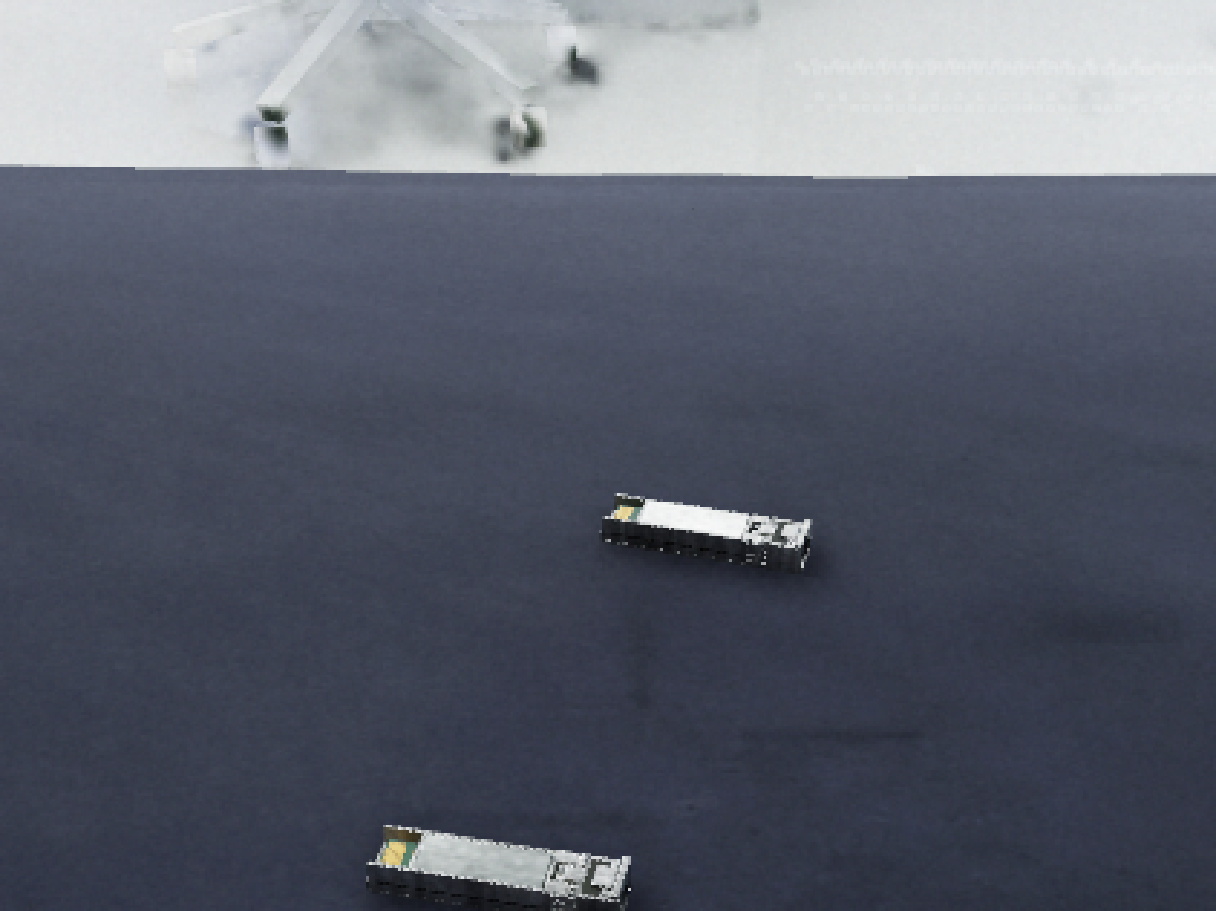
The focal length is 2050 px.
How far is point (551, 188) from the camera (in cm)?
78.7
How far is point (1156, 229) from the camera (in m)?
0.76
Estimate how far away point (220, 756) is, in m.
0.49
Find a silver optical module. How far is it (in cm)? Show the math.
Location: (453, 883)
Edge pixels: (375, 860), (630, 895)
Span in the image = sqrt((630 - 375)^2 + (895 - 860)^2) = 257 px
Physical span: about 5.7 cm
Depth = focal length * physical span / span in the image = 2050 * 5.7 / 257 = 45.5 cm
